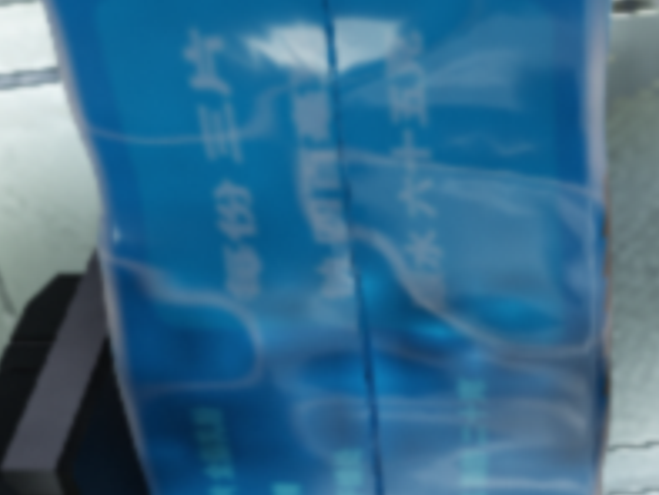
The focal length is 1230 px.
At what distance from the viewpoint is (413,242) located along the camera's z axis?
0.368 feet

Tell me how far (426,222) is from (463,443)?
32mm

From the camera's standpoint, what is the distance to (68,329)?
0.13 meters

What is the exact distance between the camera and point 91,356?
0.13 metres

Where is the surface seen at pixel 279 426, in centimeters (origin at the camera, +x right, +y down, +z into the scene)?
(-0.5, 1.9, 13.1)

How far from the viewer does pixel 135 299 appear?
0.12 metres

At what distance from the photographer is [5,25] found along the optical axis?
0.574ft

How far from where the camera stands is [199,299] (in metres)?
0.12

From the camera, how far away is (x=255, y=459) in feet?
0.44

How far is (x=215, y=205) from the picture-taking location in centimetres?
11.2

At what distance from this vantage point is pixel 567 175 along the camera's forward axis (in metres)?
0.10

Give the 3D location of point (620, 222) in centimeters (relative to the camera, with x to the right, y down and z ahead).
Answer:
(4.4, -0.4, 18.0)

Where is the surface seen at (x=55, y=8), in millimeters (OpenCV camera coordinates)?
(-21, -19, 100)

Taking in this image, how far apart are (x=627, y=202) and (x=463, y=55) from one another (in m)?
0.09
